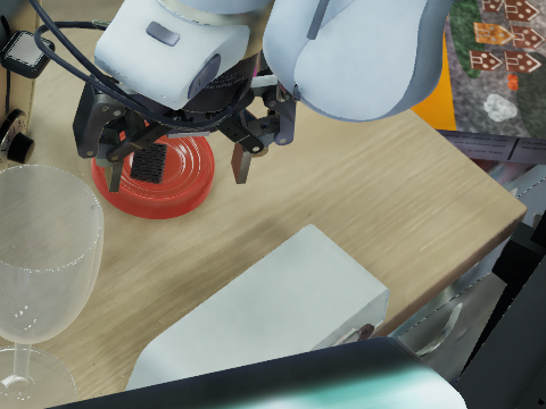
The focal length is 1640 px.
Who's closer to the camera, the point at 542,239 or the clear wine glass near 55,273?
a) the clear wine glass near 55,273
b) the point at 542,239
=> a)
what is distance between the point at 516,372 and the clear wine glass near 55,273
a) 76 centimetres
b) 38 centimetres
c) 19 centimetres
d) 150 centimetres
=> b)
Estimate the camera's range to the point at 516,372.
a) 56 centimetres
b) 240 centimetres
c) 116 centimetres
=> c)
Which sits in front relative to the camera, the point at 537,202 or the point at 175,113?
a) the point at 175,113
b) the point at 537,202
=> a)
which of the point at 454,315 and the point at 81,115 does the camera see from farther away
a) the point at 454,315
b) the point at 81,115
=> a)
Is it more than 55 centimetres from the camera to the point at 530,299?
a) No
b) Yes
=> b)
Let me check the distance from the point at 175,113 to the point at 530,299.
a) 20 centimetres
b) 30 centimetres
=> b)
